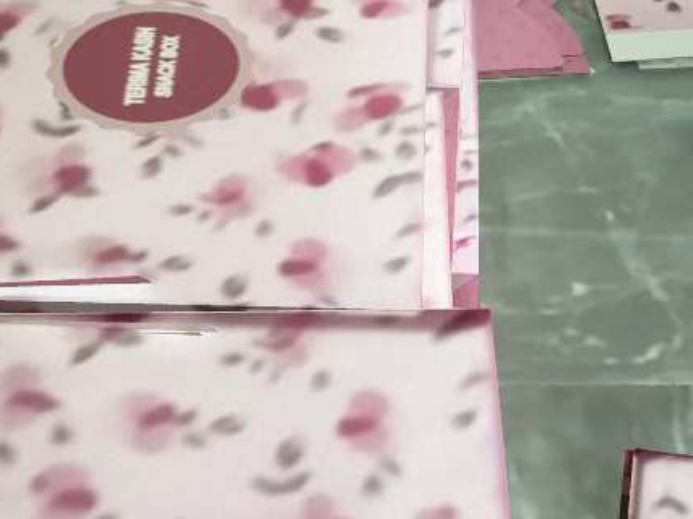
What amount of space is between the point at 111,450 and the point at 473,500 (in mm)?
65

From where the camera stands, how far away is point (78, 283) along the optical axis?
39.6cm

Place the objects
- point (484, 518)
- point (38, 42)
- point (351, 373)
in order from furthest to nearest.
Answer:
point (38, 42) > point (351, 373) > point (484, 518)

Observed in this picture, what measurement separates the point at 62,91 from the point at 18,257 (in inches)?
1.91

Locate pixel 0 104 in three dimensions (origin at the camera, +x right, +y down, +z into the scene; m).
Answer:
(-0.072, -0.032, 0.433)

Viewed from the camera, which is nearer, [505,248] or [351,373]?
[351,373]

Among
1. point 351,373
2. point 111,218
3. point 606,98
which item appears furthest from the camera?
point 606,98

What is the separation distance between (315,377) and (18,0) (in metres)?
0.13

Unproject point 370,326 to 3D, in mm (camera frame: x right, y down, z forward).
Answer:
(5, 13, 389)

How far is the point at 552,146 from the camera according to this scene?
0.74 m

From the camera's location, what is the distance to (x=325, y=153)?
422 mm

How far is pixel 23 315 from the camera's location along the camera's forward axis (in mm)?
391

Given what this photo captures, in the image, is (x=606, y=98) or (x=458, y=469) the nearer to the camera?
(x=458, y=469)

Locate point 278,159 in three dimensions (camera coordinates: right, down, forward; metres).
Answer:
(-0.014, -0.020, 0.421)

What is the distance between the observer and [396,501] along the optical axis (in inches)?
14.19

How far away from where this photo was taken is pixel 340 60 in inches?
17.42

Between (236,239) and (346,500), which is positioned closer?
(346,500)

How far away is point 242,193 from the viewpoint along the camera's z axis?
414 millimetres

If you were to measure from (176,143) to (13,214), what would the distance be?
0.04 metres

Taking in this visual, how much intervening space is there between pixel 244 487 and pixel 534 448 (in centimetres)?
29.1

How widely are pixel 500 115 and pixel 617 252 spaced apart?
0.08 metres

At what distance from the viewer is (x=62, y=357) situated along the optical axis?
0.38m

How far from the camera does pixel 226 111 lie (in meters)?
0.43
